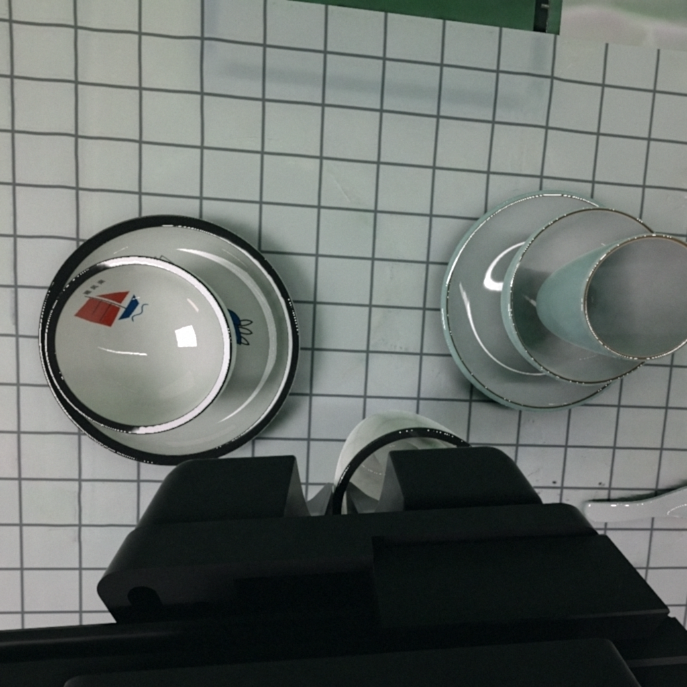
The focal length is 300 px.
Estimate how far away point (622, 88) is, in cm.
25.5
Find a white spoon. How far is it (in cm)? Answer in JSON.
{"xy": [618, 510], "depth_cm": 26.7}
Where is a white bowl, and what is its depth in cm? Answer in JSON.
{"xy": [120, 336], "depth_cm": 21.9}
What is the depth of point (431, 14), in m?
0.24
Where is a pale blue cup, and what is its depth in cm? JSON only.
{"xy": [640, 324], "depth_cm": 20.4}
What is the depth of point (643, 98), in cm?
25.7
